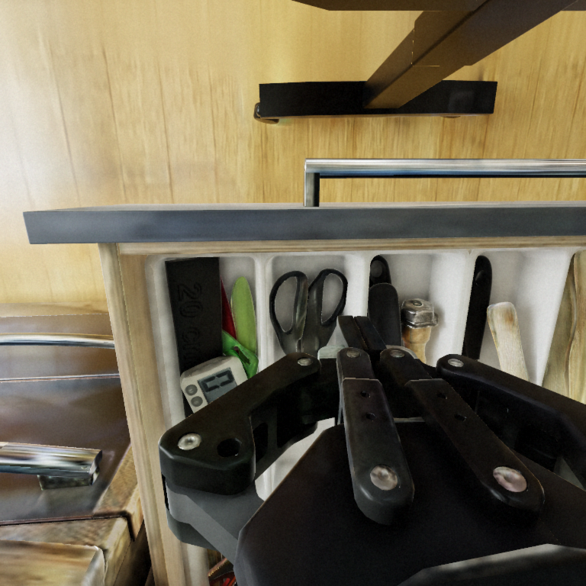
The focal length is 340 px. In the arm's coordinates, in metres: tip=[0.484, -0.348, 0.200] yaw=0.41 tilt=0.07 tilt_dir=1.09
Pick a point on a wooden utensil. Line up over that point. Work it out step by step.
Wooden utensil: at (510, 342)
Where the gripper would land: (309, 262)
Error right in the picture: about 0.200 m
Error up in the picture: about -0.075 m
Picture right, in the arm's axes = (cos(yaw), sin(yaw)) = (cos(0.41), sin(0.41)) = (0.917, 0.399)
Picture up, in the arm's axes = (-sin(yaw), cos(yaw)) = (-0.399, 0.917)
Move = error right * picture right + error up * picture up = 0.200 * (0.917, 0.399) + (-0.075) * (-0.399, 0.917) = (0.213, 0.011) m
New position = tip + move = (0.484, -0.348) + (0.213, 0.011) = (0.697, -0.337) m
Length of the move = sqrt(0.213^2 + 0.011^2) = 0.213 m
Lined up already (within 0.02 m)? 0.213 >= 0.02, so no
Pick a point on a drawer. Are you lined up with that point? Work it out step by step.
Drawer: at (316, 220)
Where the gripper would land: (309, 262)
Error right in the picture: about -0.010 m, ignoring height (the point only appears right of the landing spot because of the viewpoint)
Error up in the picture: about 0.050 m
Picture right, in the arm's axes = (cos(yaw), sin(yaw)) = (cos(0.41), sin(0.41)) = (0.917, 0.399)
Picture up, in the arm's axes = (-sin(yaw), cos(yaw)) = (-0.399, 0.917)
Move = error right * picture right + error up * picture up = -0.010 * (0.917, 0.399) + 0.050 * (-0.399, 0.917) = (-0.029, 0.042) m
New position = tip + move = (0.484, -0.348) + (-0.029, 0.042) = (0.455, -0.306) m
Length of the move = sqrt((-0.029)^2 + 0.042^2) = 0.051 m
Lined up (within 0.02 m)? 0.051 >= 0.02, so no
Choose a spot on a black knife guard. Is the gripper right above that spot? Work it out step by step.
Black knife guard: at (201, 329)
Where the gripper would land: (309, 262)
Error right in the picture: about -0.108 m
Error up in the picture: about -0.062 m
Picture right, in the arm's axes = (cos(yaw), sin(yaw)) = (cos(0.41), sin(0.41)) = (0.917, 0.399)
Picture up, in the arm's axes = (-sin(yaw), cos(yaw)) = (-0.399, 0.917)
Move = error right * picture right + error up * picture up = -0.108 * (0.917, 0.399) + (-0.062) * (-0.399, 0.917) = (-0.074, -0.100) m
New position = tip + move = (0.484, -0.348) + (-0.074, -0.100) = (0.410, -0.448) m
Length of the move = sqrt((-0.074)^2 + (-0.100)^2) = 0.124 m
Lined up (within 0.02 m)? 0.124 >= 0.02, so no
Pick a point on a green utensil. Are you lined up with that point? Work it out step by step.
Green utensil: at (240, 300)
Where the gripper would land: (309, 262)
Error right in the picture: about -0.070 m
Error up in the picture: about -0.037 m
Picture right, in the arm's axes = (cos(yaw), sin(yaw)) = (cos(0.41), sin(0.41)) = (0.917, 0.399)
Picture up, in the arm's axes = (-sin(yaw), cos(yaw)) = (-0.399, 0.917)
Move = error right * picture right + error up * picture up = -0.070 * (0.917, 0.399) + (-0.037) * (-0.399, 0.917) = (-0.049, -0.062) m
New position = tip + move = (0.484, -0.348) + (-0.049, -0.062) = (0.435, -0.410) m
Length of the move = sqrt((-0.049)^2 + (-0.062)^2) = 0.079 m
Lined up (within 0.02 m)? 0.079 >= 0.02, so no
